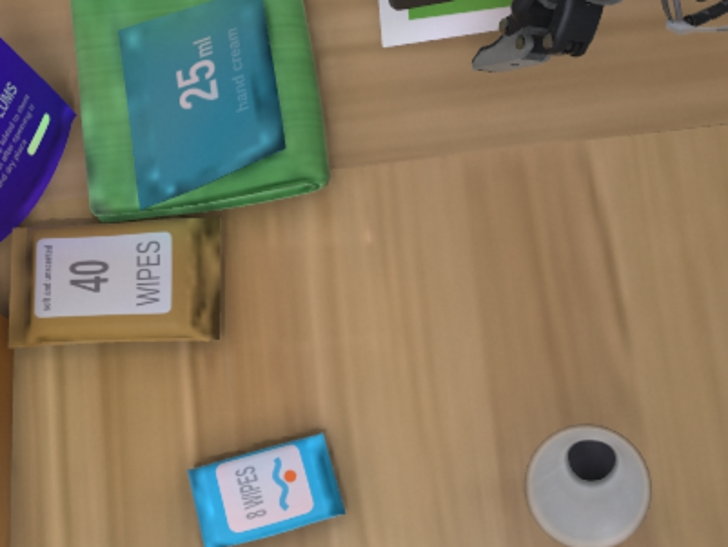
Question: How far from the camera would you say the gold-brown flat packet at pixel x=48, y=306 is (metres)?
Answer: 0.787

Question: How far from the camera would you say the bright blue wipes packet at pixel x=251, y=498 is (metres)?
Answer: 0.765

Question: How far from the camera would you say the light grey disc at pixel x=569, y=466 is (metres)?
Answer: 0.773

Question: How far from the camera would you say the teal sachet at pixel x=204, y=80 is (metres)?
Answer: 0.808

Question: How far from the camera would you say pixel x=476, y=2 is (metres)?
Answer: 0.840

